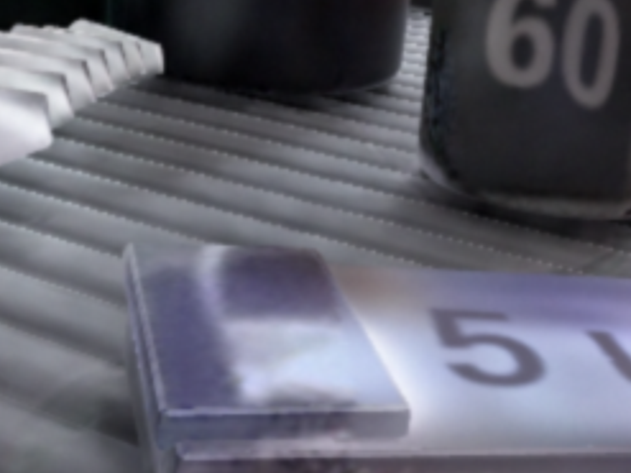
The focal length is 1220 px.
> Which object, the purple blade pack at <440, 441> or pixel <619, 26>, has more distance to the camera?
Pixel <619, 26>.
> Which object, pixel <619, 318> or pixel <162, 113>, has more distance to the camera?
Pixel <162, 113>.
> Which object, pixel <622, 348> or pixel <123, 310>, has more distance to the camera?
Pixel <123, 310>.
